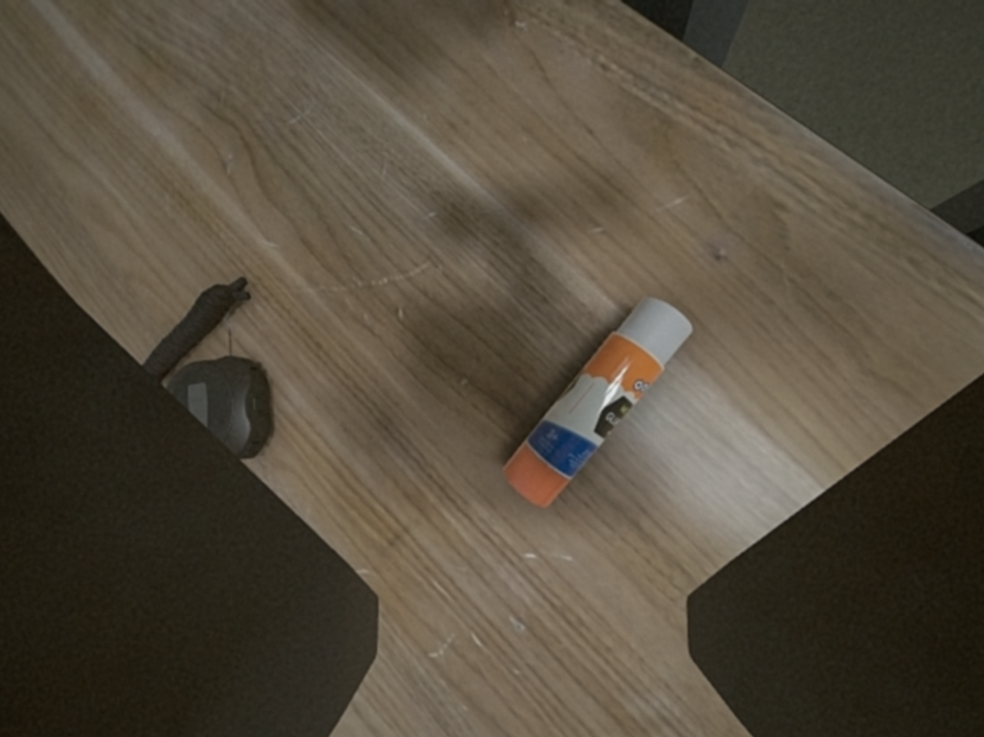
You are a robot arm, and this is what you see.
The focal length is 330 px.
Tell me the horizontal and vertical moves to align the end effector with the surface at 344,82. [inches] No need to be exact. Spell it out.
four inches left and nine inches up
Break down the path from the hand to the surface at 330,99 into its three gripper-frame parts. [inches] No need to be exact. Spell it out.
four inches left, nine inches up and four inches forward
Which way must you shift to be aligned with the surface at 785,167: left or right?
right
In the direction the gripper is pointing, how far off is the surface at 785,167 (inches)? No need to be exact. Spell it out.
three inches
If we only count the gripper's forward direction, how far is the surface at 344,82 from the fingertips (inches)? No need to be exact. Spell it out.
four inches
